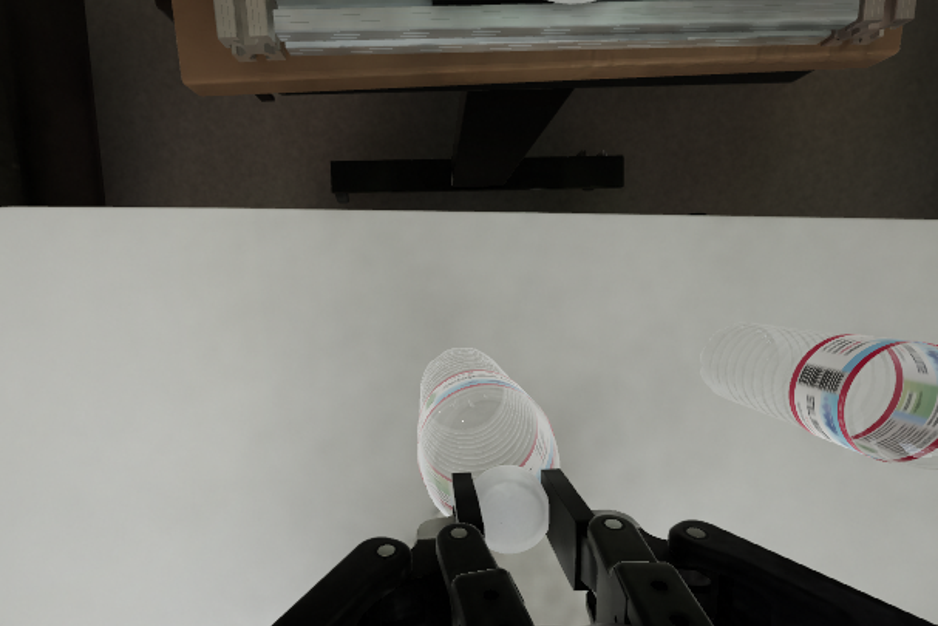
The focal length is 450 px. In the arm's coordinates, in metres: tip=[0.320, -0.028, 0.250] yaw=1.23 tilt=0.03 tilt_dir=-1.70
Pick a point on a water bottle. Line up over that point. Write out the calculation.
Water bottle: at (849, 373)
Spot straight below the gripper: (468, 385)
Error right in the picture ≈ 0.191 m
Error up in the picture ≈ 0.023 m
Picture right, in the arm's axes = (cos(yaw), sin(yaw)) = (cos(1.23), sin(1.23)) = (0.334, 0.942)
Picture up, in the arm's axes = (-sin(yaw), cos(yaw)) = (-0.942, 0.334)
Move = error right × picture right + error up × picture up = 0.191 × (0.334, 0.942) + 0.023 × (-0.942, 0.334) = (0.042, 0.188) m
Goal = tip + move = (0.320, -0.028) + (0.042, 0.188) = (0.362, 0.160) m
Length of the move = √(0.042² + 0.188²) = 0.193 m
Lined up already (within 0.02 m)? 0.193 ≥ 0.02, so no
